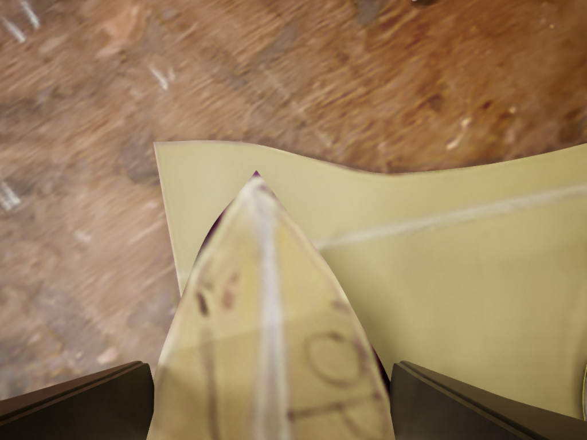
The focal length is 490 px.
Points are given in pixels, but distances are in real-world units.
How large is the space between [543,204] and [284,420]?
0.105 metres

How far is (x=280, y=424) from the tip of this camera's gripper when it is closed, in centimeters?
1.0

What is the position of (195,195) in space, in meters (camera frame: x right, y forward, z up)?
(-0.032, 0.159, 0.008)

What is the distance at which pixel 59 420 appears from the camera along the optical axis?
0.202ft

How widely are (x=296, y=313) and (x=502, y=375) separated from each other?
0.262 ft

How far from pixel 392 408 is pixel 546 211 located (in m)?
0.088

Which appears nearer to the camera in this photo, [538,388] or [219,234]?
[219,234]

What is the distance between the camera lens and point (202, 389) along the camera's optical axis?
101mm

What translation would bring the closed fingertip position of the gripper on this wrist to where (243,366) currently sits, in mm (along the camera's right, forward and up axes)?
(-5, 1, 2)

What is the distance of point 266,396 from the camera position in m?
0.100

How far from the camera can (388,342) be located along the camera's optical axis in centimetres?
14.9

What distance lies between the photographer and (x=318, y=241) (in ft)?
0.507

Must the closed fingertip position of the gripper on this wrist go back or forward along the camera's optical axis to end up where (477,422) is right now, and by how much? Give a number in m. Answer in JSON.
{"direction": "back", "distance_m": 0.044}

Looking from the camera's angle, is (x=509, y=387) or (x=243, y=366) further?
(x=509, y=387)

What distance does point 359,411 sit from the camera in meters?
0.100

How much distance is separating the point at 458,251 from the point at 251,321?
0.078m

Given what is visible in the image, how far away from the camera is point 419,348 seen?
148 millimetres

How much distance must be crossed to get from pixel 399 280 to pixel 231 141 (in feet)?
0.229

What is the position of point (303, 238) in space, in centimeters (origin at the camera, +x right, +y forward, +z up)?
(0.2, 10.4, -0.4)

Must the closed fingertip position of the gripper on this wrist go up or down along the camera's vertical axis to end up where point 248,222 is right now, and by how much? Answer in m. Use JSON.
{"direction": "up", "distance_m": 0.032}

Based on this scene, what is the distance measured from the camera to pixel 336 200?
0.156 m

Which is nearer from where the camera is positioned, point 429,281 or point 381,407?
point 381,407

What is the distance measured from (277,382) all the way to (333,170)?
77mm

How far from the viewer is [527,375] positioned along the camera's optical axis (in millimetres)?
145

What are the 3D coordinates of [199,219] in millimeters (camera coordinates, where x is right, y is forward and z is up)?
(-30, 158, 0)
